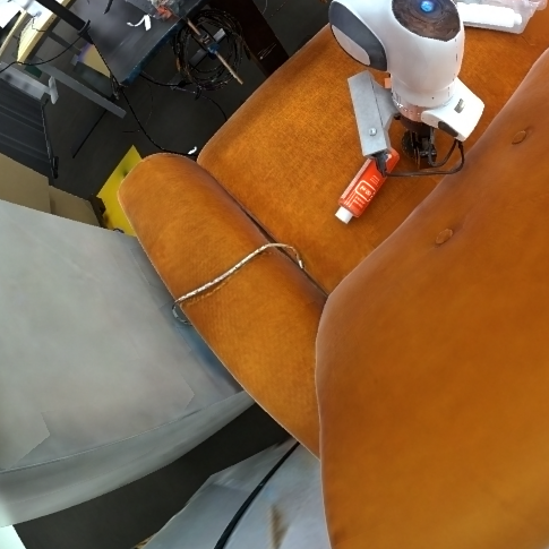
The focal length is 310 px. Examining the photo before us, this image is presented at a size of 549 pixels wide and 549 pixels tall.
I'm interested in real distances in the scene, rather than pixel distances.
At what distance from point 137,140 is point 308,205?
1344 millimetres

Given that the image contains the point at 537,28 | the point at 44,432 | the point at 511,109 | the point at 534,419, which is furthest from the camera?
the point at 537,28

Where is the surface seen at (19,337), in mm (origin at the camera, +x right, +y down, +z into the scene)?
(-322, 98, 308)

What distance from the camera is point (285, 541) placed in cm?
39.3

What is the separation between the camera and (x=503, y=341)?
0.179m

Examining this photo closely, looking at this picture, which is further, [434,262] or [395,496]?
[434,262]

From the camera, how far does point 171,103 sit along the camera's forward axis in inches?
55.90

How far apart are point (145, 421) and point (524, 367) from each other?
0.428 meters

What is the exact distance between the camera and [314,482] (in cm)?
54.5

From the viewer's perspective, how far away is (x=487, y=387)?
0.565ft

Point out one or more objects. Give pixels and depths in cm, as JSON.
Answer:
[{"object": "orange bottle", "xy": [356, 199], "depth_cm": 53.2}]

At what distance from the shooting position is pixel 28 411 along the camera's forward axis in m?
0.256

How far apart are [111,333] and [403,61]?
54.5 centimetres

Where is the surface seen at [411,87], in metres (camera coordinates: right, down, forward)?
(0.158, -0.204, 0.286)

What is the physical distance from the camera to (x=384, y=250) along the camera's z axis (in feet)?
1.376

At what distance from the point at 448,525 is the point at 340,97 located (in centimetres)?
70.9

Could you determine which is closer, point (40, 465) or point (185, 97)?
point (40, 465)

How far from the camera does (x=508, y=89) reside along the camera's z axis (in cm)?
44.9
